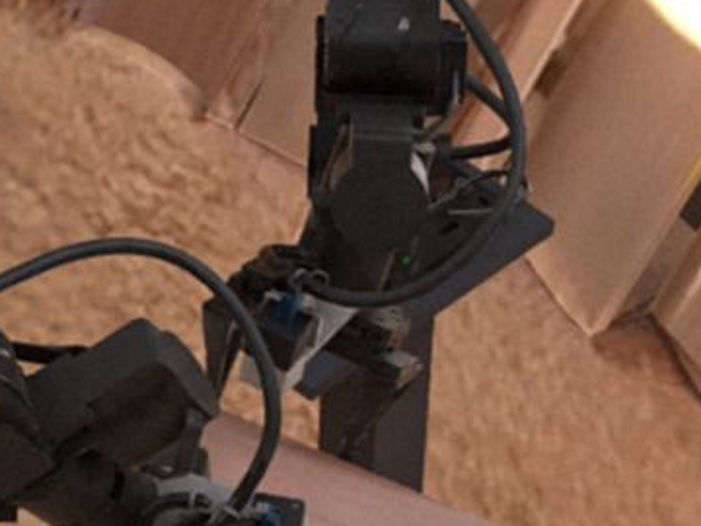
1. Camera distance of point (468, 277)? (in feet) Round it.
11 feet
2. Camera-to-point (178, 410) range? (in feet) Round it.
9 feet
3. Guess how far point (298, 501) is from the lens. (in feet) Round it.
9 feet
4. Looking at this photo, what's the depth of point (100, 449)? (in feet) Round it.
9 feet
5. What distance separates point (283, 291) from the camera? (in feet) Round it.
10 feet
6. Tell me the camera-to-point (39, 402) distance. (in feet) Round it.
9 feet
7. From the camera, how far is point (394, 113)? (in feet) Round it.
10 feet
